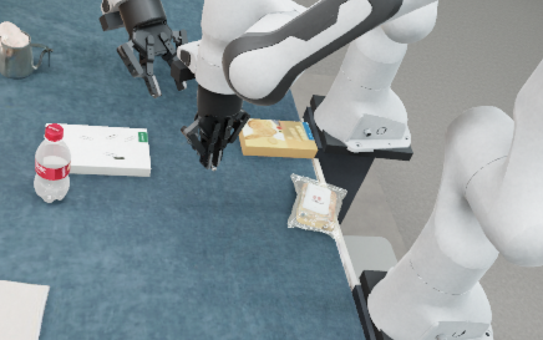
<question>Is the grey metal pitcher at (x=20, y=64) more distant from the camera than 0.65 metres?</question>
<answer>Yes.</answer>
<question>Is the plastic wrapped bread at (x=325, y=201) more distant from the camera than 0.8 metres?</question>
<answer>Yes.</answer>
<question>Is the clear bottle at (x=52, y=177) more distant from the camera than 2.3 metres?</question>
<answer>No.</answer>
